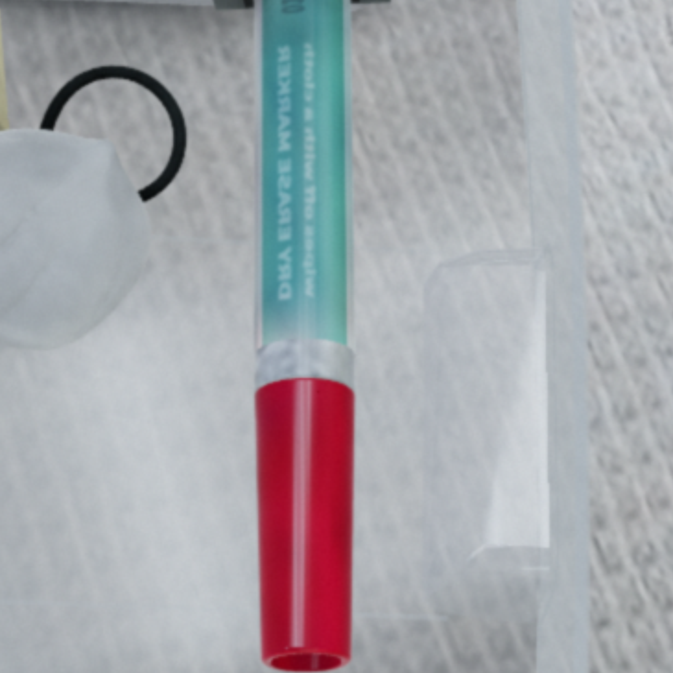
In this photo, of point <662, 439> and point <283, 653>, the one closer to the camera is point <283, 653>.
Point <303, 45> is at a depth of 45.8 cm.
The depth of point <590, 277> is 69.0 cm.
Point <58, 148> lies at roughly 51.5 cm from the camera.
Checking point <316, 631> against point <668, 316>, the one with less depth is point <316, 631>.
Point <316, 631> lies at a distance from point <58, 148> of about 12.8 cm.
